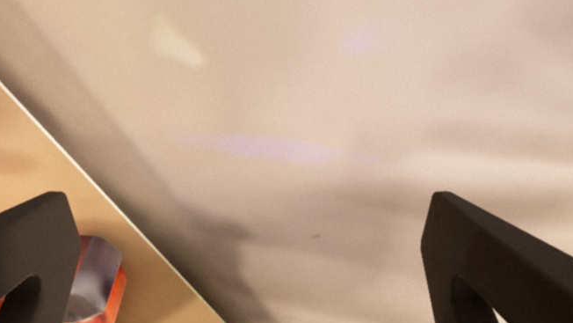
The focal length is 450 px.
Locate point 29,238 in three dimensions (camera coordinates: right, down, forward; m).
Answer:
(-0.039, 0.012, 0.068)

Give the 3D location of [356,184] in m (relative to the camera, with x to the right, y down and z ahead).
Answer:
(0.026, 0.009, 0.169)

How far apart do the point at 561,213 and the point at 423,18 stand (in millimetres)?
106

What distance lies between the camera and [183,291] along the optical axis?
7.23 inches

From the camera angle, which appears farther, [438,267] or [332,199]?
[332,199]

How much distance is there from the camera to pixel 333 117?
0.495ft

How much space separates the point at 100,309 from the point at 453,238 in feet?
0.400

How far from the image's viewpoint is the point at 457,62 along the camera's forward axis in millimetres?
141

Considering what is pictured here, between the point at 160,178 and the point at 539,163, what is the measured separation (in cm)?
13.8

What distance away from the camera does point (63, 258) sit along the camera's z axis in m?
0.079

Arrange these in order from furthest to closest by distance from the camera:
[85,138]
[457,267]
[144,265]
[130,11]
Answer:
[144,265], [85,138], [130,11], [457,267]

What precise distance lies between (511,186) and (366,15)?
0.091m

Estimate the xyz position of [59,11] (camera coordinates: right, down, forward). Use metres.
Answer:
(-0.065, -0.042, 0.126)

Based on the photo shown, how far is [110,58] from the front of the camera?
0.442 ft

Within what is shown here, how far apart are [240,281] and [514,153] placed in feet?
0.402

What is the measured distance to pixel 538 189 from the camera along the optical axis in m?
0.174

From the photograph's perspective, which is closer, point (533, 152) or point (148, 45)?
point (148, 45)

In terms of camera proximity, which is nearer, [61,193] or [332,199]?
[61,193]

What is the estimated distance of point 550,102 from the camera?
0.151 m

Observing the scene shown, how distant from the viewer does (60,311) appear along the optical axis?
0.078 meters

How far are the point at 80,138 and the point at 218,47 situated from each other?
59 millimetres

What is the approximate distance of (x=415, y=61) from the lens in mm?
140

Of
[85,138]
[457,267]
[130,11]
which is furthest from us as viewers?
[85,138]
